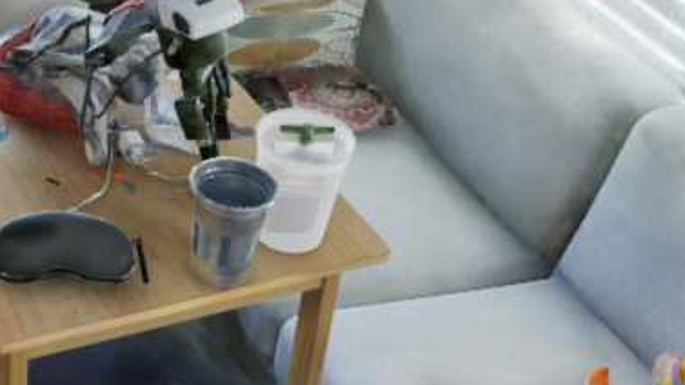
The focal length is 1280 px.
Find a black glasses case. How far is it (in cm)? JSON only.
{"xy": [73, 247], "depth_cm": 139.2}
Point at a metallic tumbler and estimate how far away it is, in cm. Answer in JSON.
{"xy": [238, 202], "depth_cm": 146.6}
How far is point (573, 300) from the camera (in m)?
2.382
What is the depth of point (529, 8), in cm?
256.1
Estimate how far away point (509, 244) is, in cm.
248.6
